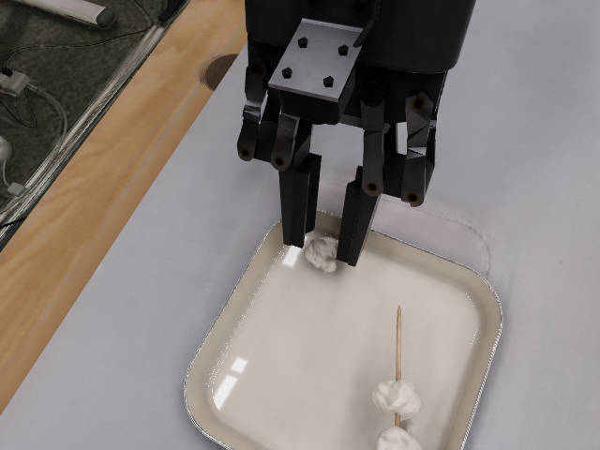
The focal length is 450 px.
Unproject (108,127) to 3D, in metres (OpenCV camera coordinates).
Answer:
(-0.173, -0.088, 0.410)

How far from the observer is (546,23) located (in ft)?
1.243

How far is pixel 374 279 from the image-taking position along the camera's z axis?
0.291 m

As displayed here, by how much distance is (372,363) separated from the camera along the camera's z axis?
267mm

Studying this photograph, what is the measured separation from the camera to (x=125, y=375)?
0.283 m

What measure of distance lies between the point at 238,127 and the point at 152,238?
112 millimetres

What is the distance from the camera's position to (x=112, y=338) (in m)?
0.295

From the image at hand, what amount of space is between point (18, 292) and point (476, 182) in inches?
13.68

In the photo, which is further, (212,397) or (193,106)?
(193,106)

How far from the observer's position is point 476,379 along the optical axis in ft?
0.811

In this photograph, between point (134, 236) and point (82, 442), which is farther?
point (134, 236)

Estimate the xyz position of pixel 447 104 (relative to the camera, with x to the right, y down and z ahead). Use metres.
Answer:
(0.114, -0.093, 0.352)

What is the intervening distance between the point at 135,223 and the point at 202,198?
5.2 centimetres

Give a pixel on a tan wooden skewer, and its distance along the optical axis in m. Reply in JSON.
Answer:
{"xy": [397, 336], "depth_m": 0.230}

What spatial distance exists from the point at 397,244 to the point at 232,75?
8.40 inches

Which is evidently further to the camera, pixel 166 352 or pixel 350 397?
pixel 166 352

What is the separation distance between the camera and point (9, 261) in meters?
0.357

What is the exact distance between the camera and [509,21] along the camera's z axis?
0.385 meters
